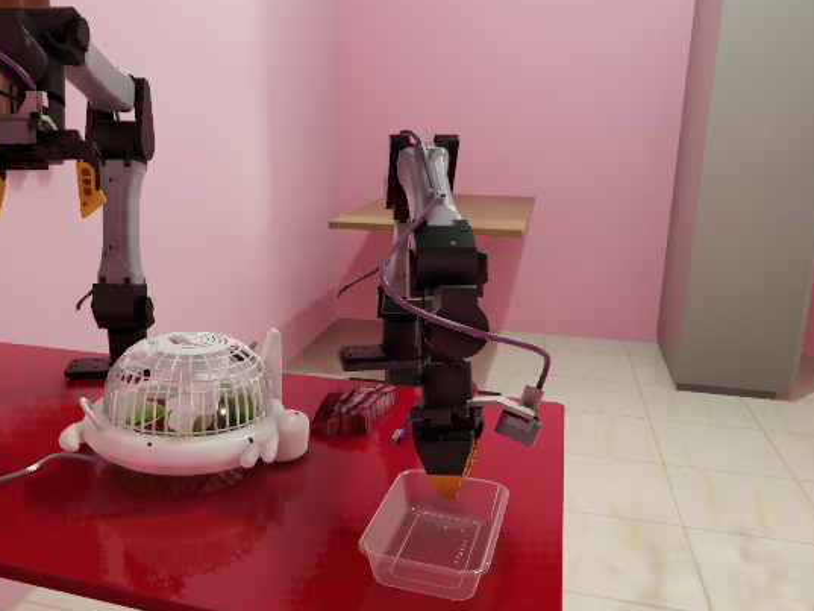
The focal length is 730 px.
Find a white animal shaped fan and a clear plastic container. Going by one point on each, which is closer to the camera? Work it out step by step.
White animal shaped fan: at (222, 428), depth ≈ 86.0 cm
Clear plastic container: at (429, 514), depth ≈ 78.0 cm
Comparison: 78.0 < 86.0
Closer: clear plastic container
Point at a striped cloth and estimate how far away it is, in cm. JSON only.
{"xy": [332, 419], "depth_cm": 97.8}
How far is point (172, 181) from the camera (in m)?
2.295
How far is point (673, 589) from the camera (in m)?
1.808
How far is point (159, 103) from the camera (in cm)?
219.4
